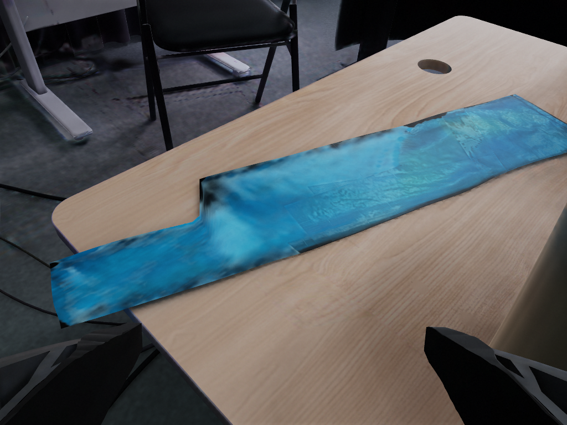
How much lateral travel brings the tool tip in line with the flat blue sheet at (457,145)?
(A) left: 19.1 cm (B) right: 19.1 cm
Answer:
B
How much lateral travel brings the tool tip in line with the surface at (368,261)?
(A) right: 6.7 cm (B) left: 6.7 cm
Answer:
A
How much lateral travel brings the tool tip in line with the surface at (93,214)?
(A) right: 17.3 cm (B) left: 17.3 cm
Answer:
B
How much lateral travel brings the tool tip in line with the surface at (309,138)?
(A) right: 2.4 cm (B) left: 2.4 cm
Answer:
A
Would moving the gripper 19 cm in its pointing direction leave it still before the flat blue sheet at (457,145)?
(A) No (B) Yes
Answer:
B
Please report the distance between the lens and the surface at (309,138).
(A) 48.3 cm (B) 71.3 cm
Answer:
A
